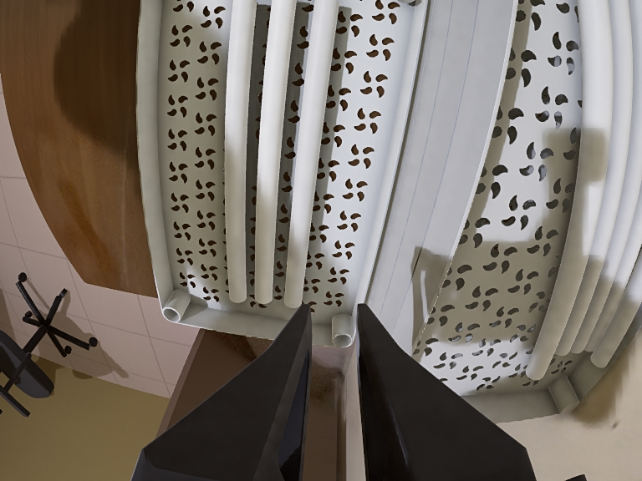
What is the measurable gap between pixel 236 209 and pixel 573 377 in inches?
13.46

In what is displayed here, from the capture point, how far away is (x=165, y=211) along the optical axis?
11.11 inches

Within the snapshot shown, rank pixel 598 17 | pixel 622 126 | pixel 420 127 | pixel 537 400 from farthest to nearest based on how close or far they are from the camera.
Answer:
pixel 537 400 → pixel 420 127 → pixel 622 126 → pixel 598 17

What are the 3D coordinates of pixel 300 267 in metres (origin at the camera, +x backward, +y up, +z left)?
(-0.285, -0.024, 0.018)

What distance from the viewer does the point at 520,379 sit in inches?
8.95

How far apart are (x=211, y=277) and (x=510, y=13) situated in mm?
318

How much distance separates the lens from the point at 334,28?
7.58 inches

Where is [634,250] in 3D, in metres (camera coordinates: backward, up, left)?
(-0.144, -0.007, -0.204)

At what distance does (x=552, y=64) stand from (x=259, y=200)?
0.231 m

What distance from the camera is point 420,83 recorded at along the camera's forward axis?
7.56 inches

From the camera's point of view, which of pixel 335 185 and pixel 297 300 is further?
pixel 297 300

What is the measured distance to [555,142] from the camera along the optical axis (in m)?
0.132

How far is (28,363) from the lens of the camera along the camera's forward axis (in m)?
1.058

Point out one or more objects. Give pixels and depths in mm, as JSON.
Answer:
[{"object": "white rod", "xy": [576, 253], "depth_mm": 149}]

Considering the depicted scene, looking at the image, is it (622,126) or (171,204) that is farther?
(171,204)

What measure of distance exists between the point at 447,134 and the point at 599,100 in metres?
0.083

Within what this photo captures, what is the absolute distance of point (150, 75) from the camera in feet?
0.687

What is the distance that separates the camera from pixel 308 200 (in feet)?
0.834
